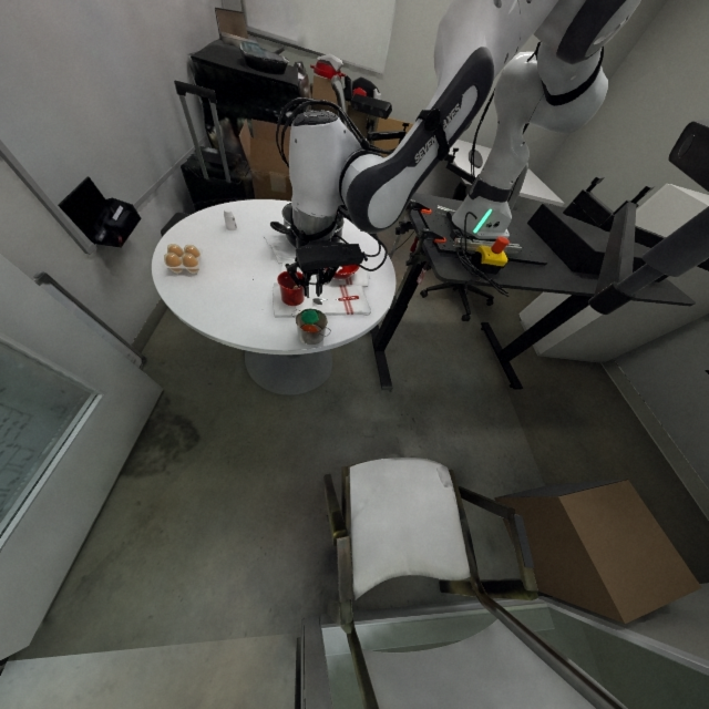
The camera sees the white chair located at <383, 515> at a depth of 783 mm.
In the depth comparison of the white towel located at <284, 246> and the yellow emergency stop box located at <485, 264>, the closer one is the yellow emergency stop box.
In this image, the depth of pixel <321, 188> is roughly 390 mm.
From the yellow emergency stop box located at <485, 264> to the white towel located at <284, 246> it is 760 mm.
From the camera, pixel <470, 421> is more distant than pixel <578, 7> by 1149 mm.
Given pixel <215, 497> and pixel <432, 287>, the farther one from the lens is pixel <432, 287>.
